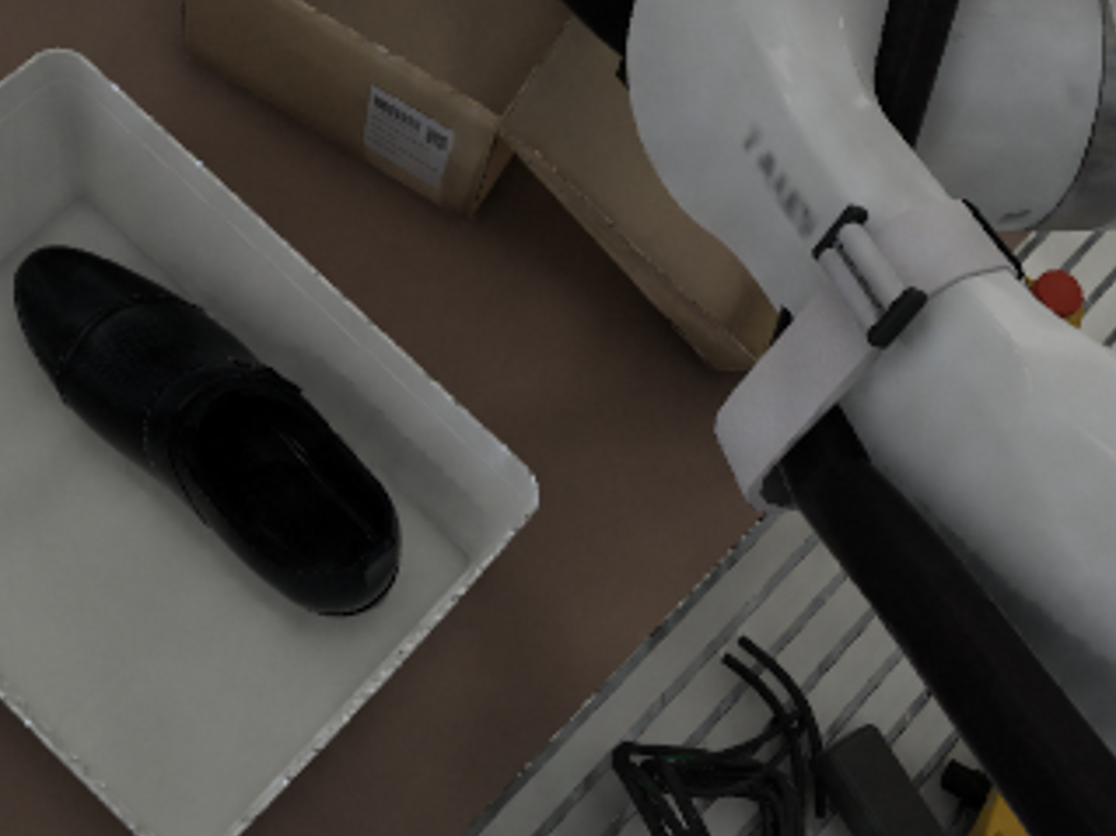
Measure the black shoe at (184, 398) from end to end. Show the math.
Real size ≈ 26.8 cm
Endpoints: (25, 258), (394, 583)
Apparent size = sqrt((394 - 25)^2 + (583 - 258)^2) = 492 px
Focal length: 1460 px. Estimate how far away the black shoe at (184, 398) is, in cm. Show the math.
Depth = focal length * real size / apparent size = 1460 * 26.8 / 492 = 79.5 cm
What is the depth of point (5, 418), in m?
0.797
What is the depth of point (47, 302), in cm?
78.2
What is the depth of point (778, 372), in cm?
33.3
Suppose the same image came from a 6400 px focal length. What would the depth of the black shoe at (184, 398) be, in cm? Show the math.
Depth = focal length * real size / apparent size = 6400 * 26.8 / 492 = 348.6 cm
